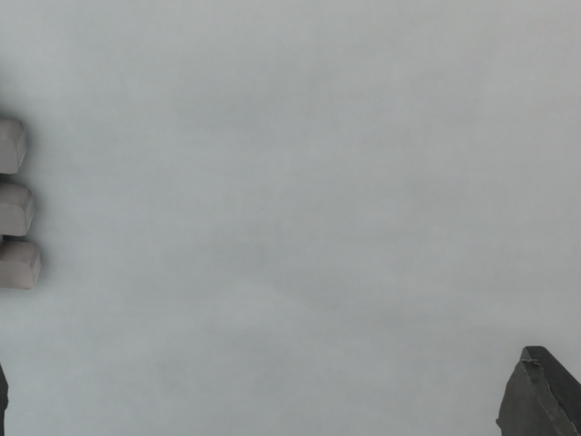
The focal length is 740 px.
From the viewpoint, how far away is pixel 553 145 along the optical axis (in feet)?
0.384

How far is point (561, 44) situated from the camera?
105 millimetres

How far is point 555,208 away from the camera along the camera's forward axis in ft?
0.415

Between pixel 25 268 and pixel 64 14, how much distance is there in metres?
0.048

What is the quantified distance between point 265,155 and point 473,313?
0.185 feet

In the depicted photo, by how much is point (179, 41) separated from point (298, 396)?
0.091 metres

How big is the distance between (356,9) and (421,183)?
0.034m

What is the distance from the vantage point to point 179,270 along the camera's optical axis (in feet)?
0.447

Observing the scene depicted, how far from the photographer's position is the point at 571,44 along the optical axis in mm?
105

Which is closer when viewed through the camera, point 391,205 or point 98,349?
point 391,205

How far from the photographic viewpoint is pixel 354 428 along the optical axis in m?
0.175

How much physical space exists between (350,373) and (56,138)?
3.18 inches

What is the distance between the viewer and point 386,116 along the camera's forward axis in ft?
0.370

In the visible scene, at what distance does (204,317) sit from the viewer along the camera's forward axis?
0.146 m

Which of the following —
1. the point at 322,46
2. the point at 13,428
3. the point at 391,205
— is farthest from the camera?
the point at 13,428

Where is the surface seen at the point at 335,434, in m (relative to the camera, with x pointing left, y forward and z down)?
(-0.011, 0.177, 0.052)

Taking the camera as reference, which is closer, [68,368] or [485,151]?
[485,151]

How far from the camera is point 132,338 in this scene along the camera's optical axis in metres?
0.150

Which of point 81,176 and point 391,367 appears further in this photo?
point 391,367

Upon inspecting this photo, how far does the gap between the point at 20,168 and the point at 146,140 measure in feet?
0.072

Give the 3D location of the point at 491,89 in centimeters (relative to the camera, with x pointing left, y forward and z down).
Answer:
(-3.0, 11.0, -1.9)

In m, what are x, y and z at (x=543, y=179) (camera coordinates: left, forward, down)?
(-0.042, 0.122, -0.006)

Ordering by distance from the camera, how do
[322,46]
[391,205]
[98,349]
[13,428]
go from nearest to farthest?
[322,46] < [391,205] < [98,349] < [13,428]
